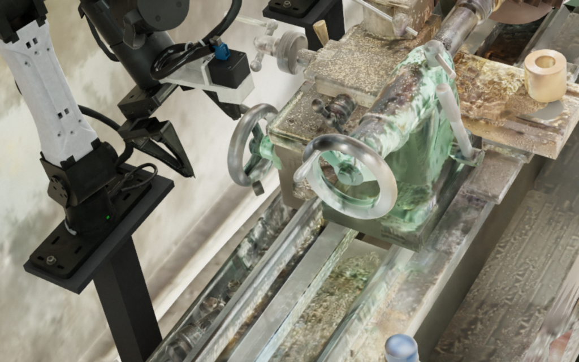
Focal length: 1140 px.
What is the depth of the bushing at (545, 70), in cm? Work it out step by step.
True size ≈ 6.9 cm
Opposite edges: (545, 49), (545, 102)
Apparent size = 102 - 49 = 53 px
Distance from the camera = focal length * true size / apparent size = 1140 * 6.9 / 53 = 148.4 cm
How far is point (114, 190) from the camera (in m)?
1.592
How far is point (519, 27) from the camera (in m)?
1.719
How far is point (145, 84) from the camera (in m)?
1.166
